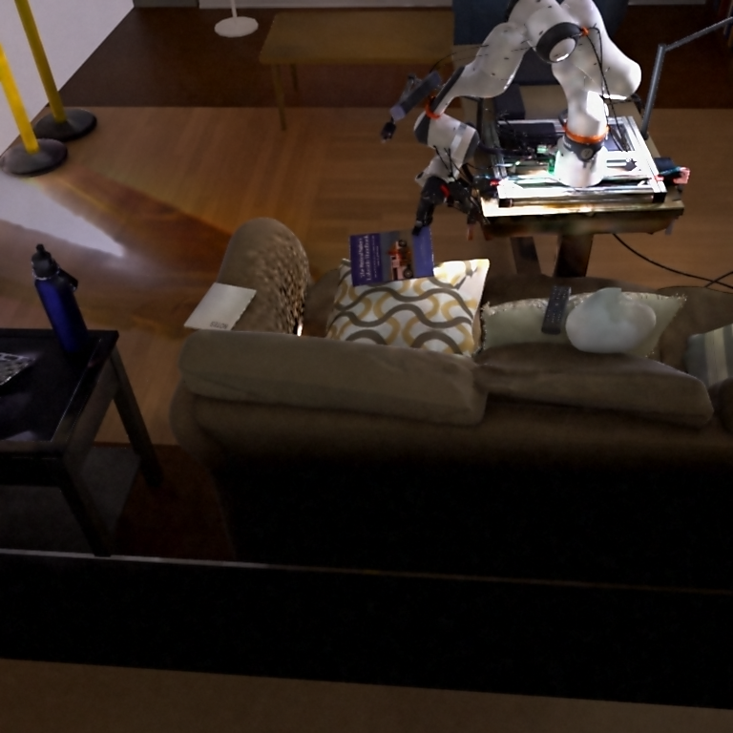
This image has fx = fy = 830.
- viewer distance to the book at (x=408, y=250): 2.33 m.
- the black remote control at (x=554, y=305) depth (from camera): 2.02 m.
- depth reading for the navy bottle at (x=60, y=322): 2.17 m.
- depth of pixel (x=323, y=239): 3.68 m.
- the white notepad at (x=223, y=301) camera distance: 2.27 m.
